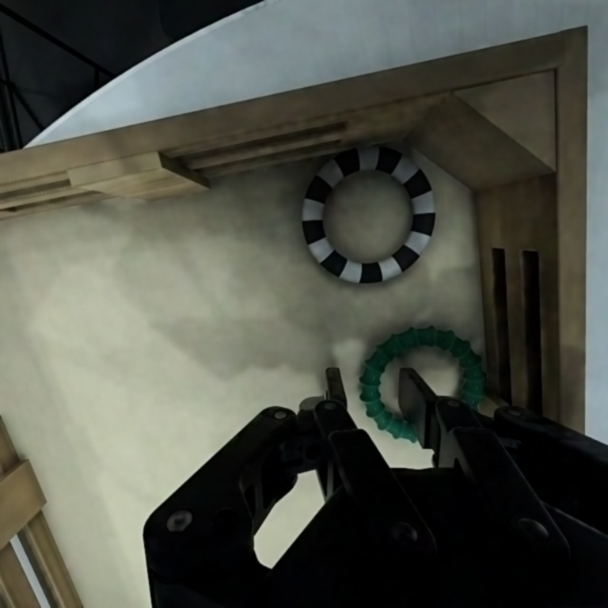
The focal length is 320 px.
Is the surface at [200, 137] nearer to the point the photo was taken from than the surface at [72, 430]? Yes or no?
Answer: yes
I'd like to know the distance between the dark green ring seen at [395, 348] and the surface at [478, 243]. A rough figure will do. Spell it out.
Answer: six centimetres
Out of the surface at [457, 332] and the surface at [153, 515], which one is the farther away?
Answer: the surface at [457, 332]
What distance is the dark green ring seen at [395, 348] from the camera at? A rough figure will do. Spell it out.
Answer: fifteen centimetres
Say which is nearer to the lens: the surface at [237, 73] or the surface at [336, 575].
Answer: the surface at [336, 575]
